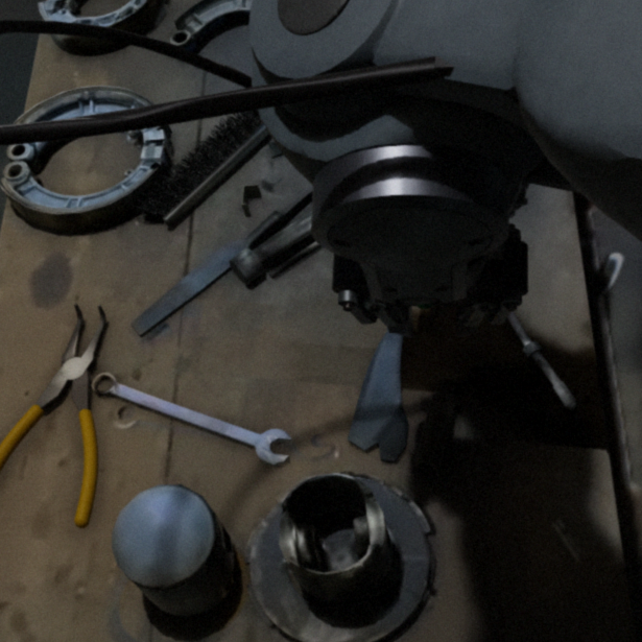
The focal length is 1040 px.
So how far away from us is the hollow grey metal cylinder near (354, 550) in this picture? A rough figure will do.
24 in
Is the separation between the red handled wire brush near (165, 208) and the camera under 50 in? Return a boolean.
true
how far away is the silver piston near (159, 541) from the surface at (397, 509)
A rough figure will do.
5 in
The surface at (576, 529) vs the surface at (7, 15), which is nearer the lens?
the surface at (576, 529)
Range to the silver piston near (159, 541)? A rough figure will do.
22 in
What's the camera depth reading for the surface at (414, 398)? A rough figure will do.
26 in
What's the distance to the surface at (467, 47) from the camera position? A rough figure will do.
10 in
